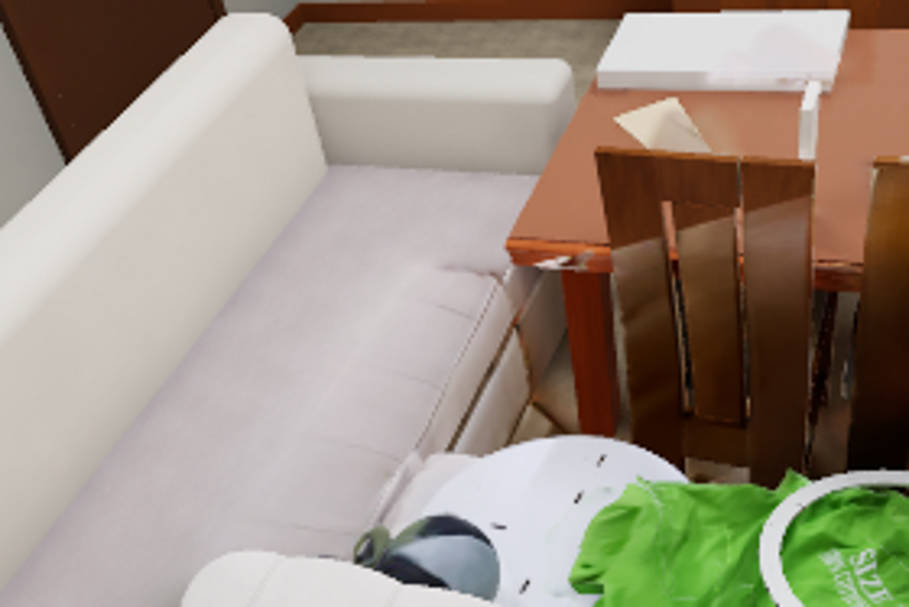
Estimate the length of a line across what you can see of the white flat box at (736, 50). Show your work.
True size ~ 46.2 cm
Edge pixels: (607, 50), (843, 50)
Size in the image = 843 - 607 = 236 px
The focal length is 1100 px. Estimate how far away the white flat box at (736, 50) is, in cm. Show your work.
Depth = focal length * true size / size in the image = 1100 * 46.2 / 236 = 215.3 cm
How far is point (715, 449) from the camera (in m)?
2.16
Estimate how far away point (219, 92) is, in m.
2.35
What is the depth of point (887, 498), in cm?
166.0
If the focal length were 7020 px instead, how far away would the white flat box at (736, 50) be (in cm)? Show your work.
Depth = focal length * true size / size in the image = 7020 * 46.2 / 236 = 1374.3 cm
